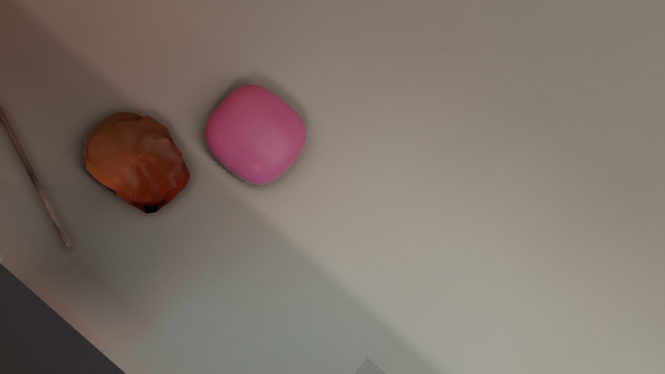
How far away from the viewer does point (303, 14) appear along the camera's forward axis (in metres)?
0.740

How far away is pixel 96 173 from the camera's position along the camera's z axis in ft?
2.269

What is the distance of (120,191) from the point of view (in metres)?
0.696

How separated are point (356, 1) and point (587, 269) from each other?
0.315 meters

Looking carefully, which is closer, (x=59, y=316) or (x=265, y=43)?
(x=59, y=316)

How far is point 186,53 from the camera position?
0.729 metres

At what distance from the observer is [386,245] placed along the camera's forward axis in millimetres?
720

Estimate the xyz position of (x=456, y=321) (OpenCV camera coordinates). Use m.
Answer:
(0.107, 0.117, 0.717)

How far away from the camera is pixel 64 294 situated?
69.8 cm

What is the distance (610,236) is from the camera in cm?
73.4

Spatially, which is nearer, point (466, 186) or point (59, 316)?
point (59, 316)

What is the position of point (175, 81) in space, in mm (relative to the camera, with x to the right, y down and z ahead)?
(-137, -93, 725)

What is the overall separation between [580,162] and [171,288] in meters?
0.377

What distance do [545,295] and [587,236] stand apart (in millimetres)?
66

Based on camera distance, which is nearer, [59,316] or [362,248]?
[59,316]

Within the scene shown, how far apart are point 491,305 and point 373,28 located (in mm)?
267

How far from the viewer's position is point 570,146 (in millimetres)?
742
